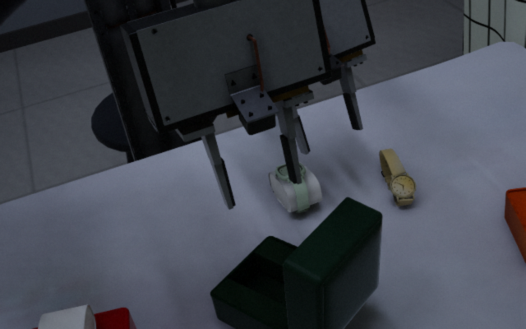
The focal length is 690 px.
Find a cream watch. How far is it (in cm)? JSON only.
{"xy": [396, 183], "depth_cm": 83.4}
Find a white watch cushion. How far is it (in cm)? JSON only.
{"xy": [282, 190], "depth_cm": 84.8}
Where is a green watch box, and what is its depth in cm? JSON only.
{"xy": [320, 272], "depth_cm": 58.0}
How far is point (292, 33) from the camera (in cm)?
55.2
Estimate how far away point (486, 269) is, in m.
0.743
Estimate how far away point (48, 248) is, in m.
0.874
